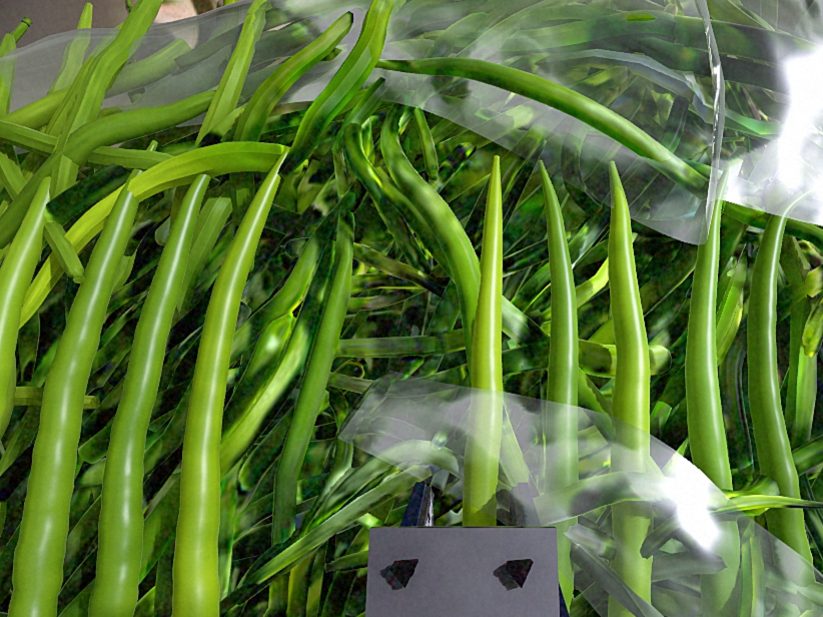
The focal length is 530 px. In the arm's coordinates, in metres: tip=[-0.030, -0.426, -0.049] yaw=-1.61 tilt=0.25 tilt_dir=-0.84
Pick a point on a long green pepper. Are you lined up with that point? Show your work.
Long green pepper: at (57, 461)
Spot straight below the gripper: (467, 510)
Error right in the picture ≈ -0.145 m
Error up in the picture ≈ 0.018 m
Picture right, in the arm's axes = (cos(yaw), sin(yaw)) = (cos(-1.61), sin(-1.61)) = (-0.039, -0.999)
Picture up, in the arm's axes = (-sin(yaw), cos(yaw)) = (0.999, -0.039)
Move = error right × picture right + error up × picture up = -0.145 × (-0.039, -0.999) + 0.018 × (0.999, -0.039) = (0.024, 0.144) m
Target = tip + move = (-0.030, -0.426) + (0.024, 0.144) = (-0.006, -0.282) m
Length of the move = √(0.024² + 0.144²) = 0.146 m
Lined up (within 0.02 m)? 0.146 ≥ 0.02, so no
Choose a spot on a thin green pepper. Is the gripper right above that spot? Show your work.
Thin green pepper: at (713, 446)
Spot straight below the gripper: (467, 510)
Error right in the picture ≈ 0.085 m
Error up in the picture ≈ 0.024 m
Picture right, in the arm's axes = (cos(yaw), sin(yaw)) = (cos(-1.61), sin(-1.61)) = (-0.039, -0.999)
Picture up, in the arm's axes = (-sin(yaw), cos(yaw)) = (0.999, -0.039)
Move = error right × picture right + error up × picture up = 0.085 × (-0.039, -0.999) + 0.024 × (0.999, -0.039) = (0.021, -0.086) m
Target = tip + move = (-0.030, -0.426) + (0.021, -0.086) = (-0.009, -0.512) m
Length of the move = √(0.021² + (-0.086)²) = 0.089 m
Lined up (within 0.02 m)? 0.089 ≥ 0.02, so no
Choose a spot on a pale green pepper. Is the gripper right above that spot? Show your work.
Pale green pepper: at (484, 347)
Spot straight below the gripper: (467, 510)
Error right in the picture ≈ 0.007 m
Error up in the picture ≈ 0.059 m
Picture right, in the arm's axes = (cos(yaw), sin(yaw)) = (cos(-1.61), sin(-1.61)) = (-0.039, -0.999)
Picture up, in the arm's axes = (-sin(yaw), cos(yaw)) = (0.999, -0.039)
Move = error right × picture right + error up × picture up = 0.007 × (-0.039, -0.999) + 0.059 × (0.999, -0.039) = (0.059, -0.009) m
Target = tip + move = (-0.030, -0.426) + (0.059, -0.009) = (0.029, -0.435) m
Length of the move = √(0.059² + (-0.009)²) = 0.060 m
Lined up (within 0.02 m)? 0.060 ≥ 0.02, so no
